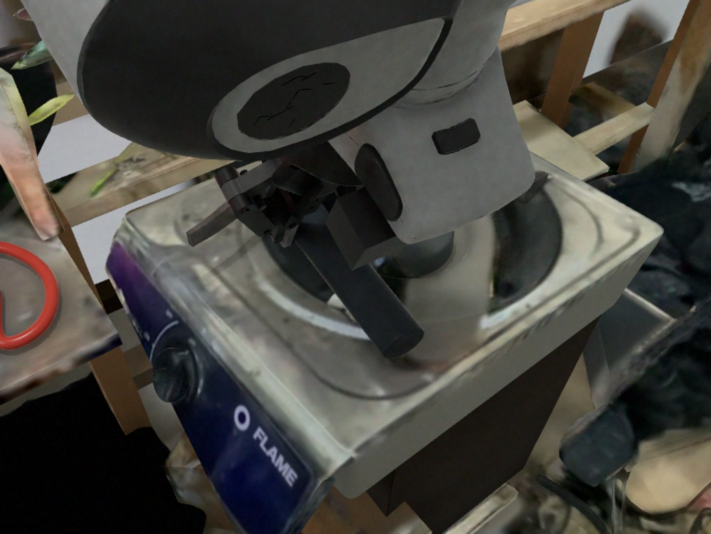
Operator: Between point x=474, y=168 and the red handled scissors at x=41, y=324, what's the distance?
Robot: about 12.7 inches
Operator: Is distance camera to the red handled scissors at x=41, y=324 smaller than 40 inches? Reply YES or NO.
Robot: YES
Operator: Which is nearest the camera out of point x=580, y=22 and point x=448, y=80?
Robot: point x=448, y=80
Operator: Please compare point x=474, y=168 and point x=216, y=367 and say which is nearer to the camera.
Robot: point x=474, y=168
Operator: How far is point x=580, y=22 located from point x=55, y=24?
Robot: about 43.8 inches
